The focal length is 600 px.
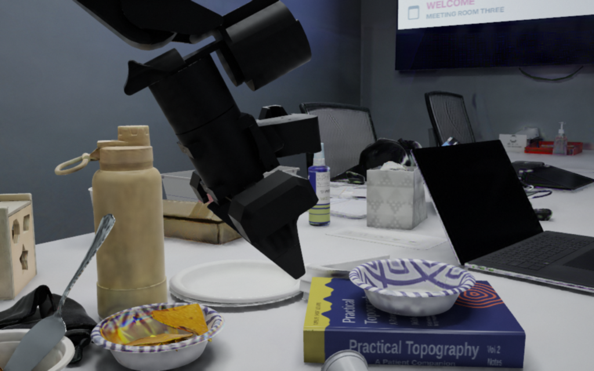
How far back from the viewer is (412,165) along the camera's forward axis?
2.31 metres

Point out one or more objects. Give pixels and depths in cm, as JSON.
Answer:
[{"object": "laptop", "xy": [502, 221], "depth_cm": 120.1}, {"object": "patterned bowl", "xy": [433, 297], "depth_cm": 67.7}, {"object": "white plate", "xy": [245, 282], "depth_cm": 98.0}, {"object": "tissue box", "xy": [401, 190], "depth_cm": 136.1}, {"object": "corn chip", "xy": [184, 315], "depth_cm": 68.8}]

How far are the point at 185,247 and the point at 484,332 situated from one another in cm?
71.6

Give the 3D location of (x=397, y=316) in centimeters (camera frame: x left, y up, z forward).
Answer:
(-11.7, -15.2, 70.1)

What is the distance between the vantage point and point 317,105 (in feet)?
7.43

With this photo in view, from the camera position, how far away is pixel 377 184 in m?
1.38

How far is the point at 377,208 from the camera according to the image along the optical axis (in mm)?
1388

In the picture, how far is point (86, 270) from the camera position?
3.487 ft

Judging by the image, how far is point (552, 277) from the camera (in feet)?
3.13

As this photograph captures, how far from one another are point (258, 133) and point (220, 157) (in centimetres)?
3.8

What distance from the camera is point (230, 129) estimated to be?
48.8 centimetres

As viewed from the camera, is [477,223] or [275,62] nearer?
[275,62]

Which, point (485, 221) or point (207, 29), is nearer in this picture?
point (207, 29)

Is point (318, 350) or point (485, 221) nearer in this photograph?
point (318, 350)

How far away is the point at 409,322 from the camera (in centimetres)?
68.2

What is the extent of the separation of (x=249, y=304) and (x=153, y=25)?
1.627ft

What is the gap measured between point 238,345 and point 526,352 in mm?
341

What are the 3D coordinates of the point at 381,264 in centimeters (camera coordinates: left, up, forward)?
(-11.1, -10.4, 79.4)
